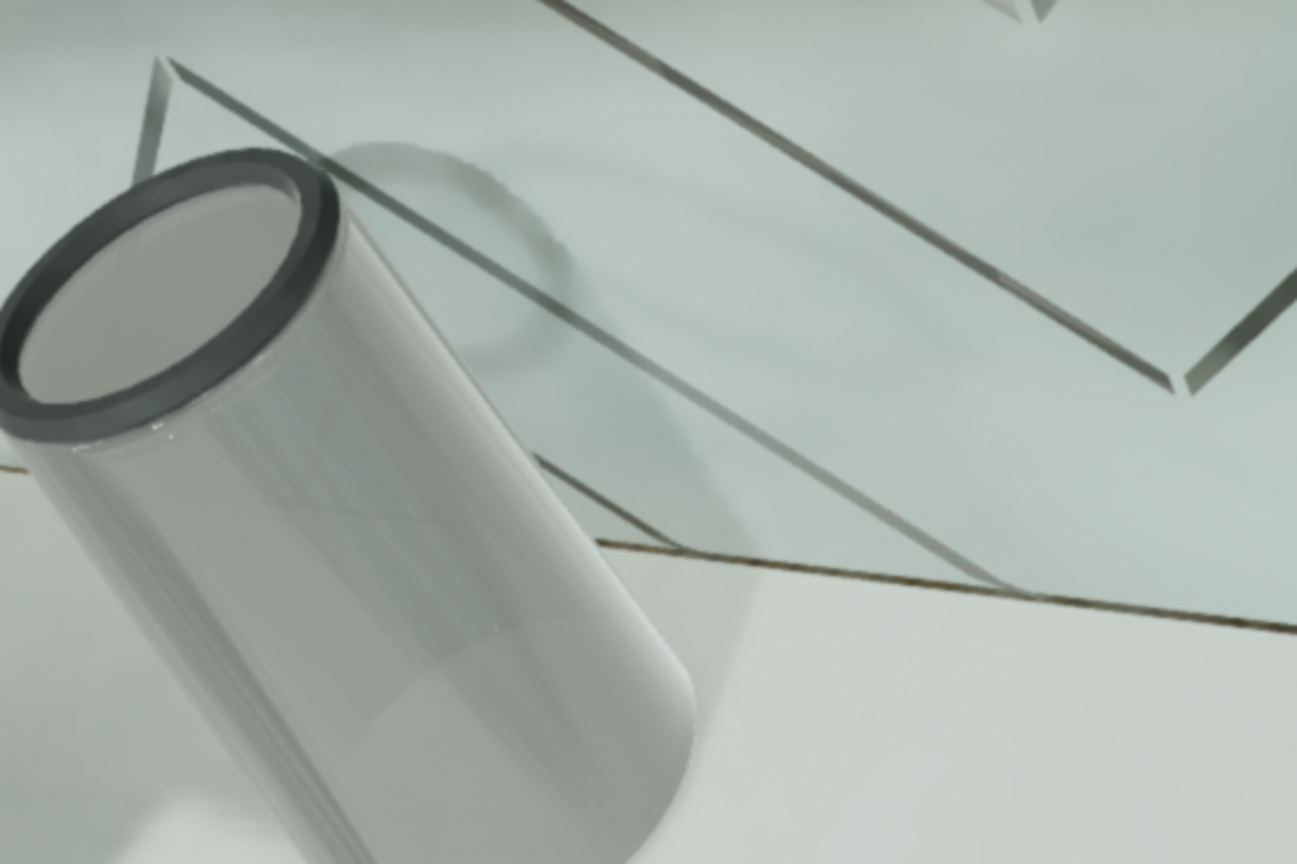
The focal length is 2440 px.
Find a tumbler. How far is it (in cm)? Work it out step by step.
Location: (323, 422)
Edges: (172, 674), (514, 430)
Apparent span = sqrt((514 - 172)^2 + (674 - 430)^2) = 420 px
Real span ≈ 5.9 cm
Distance = focal length * real span / apparent span = 2440 * 5.9 / 420 = 34.3 cm
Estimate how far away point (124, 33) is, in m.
0.379
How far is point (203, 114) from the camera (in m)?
0.384
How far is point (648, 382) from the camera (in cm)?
37.7
